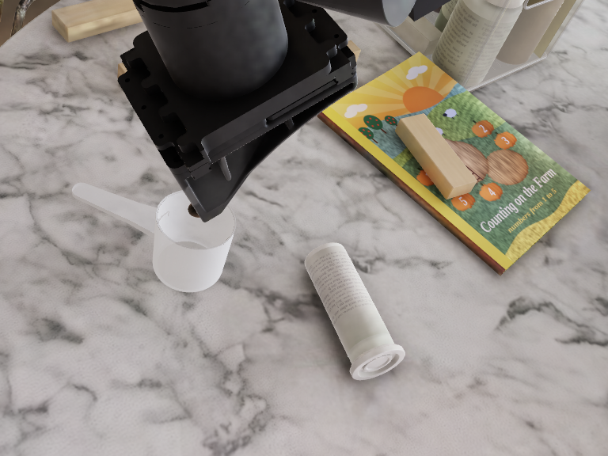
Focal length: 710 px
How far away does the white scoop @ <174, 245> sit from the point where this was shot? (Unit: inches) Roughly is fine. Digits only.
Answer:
16
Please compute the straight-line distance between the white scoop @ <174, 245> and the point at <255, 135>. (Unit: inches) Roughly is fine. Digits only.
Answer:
4
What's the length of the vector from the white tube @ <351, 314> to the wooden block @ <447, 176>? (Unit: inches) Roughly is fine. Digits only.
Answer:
6
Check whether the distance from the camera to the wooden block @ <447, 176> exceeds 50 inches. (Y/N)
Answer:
N
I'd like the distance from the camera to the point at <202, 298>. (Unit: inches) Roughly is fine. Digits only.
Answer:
18
